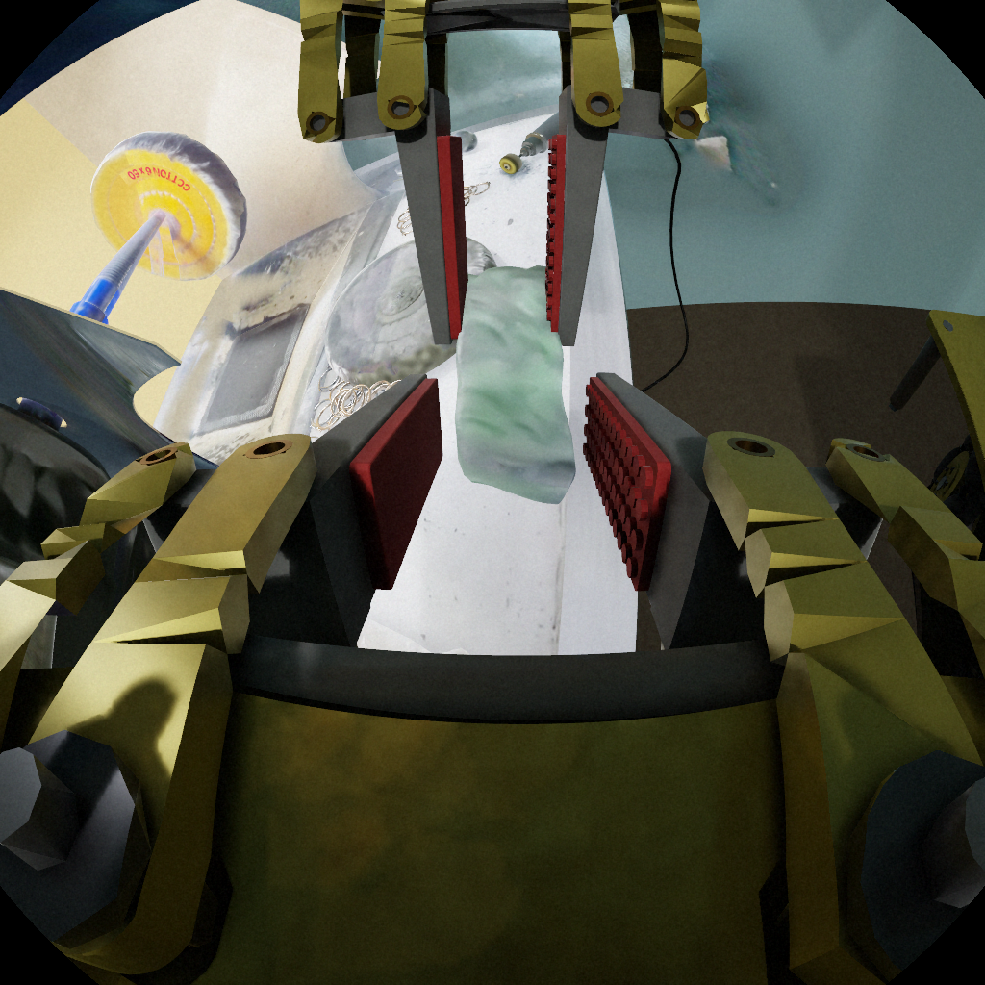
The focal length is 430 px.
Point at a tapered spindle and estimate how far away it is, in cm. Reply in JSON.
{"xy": [107, 293], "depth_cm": 18.8}
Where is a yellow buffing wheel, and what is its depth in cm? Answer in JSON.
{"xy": [187, 238], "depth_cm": 25.1}
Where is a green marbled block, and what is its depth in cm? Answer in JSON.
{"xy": [511, 377], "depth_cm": 10.8}
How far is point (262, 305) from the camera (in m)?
0.434
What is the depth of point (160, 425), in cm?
39.3
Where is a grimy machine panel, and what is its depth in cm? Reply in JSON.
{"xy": [239, 311], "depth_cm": 45.1}
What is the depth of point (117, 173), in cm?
17.1
